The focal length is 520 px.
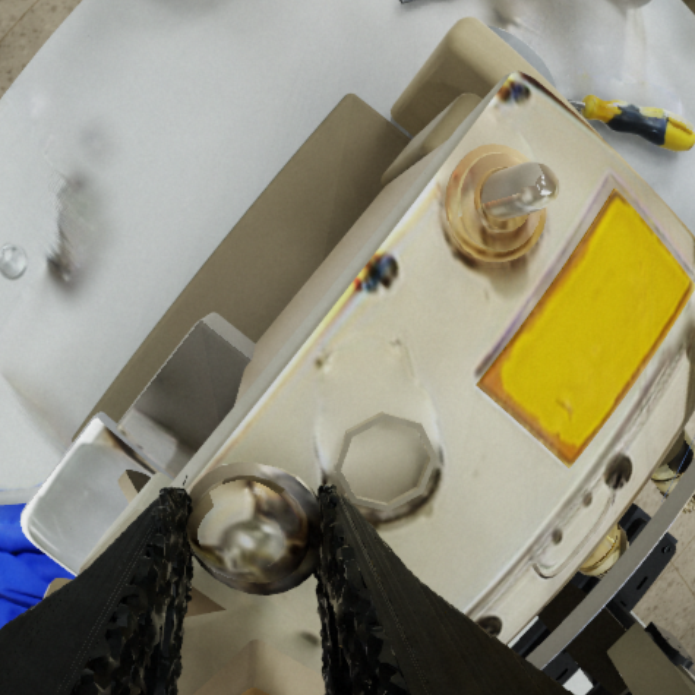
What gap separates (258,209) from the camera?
0.31m

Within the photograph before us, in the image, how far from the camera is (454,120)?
0.22 metres

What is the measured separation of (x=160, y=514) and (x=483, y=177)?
0.292ft

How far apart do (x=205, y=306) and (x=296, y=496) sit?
0.786 ft

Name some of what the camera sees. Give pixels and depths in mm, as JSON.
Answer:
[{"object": "cream overlock machine", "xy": [477, 315], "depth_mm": 114}]

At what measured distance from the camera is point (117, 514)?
239 mm

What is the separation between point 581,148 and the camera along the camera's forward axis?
113mm

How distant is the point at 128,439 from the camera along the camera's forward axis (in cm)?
24.0

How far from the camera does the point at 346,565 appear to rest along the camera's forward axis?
6.7 cm

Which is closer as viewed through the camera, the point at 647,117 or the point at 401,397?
the point at 401,397

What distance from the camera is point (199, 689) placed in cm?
11.6

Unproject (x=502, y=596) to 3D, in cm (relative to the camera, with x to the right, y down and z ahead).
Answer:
(4.3, 6.5, 12.5)

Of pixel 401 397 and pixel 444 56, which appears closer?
pixel 401 397

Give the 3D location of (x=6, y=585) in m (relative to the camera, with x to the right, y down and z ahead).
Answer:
(-0.225, 0.167, 0.276)

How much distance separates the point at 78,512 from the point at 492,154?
249 mm

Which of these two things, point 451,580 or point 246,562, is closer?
point 246,562

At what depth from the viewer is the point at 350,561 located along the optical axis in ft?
0.22

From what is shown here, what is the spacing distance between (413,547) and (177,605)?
59mm
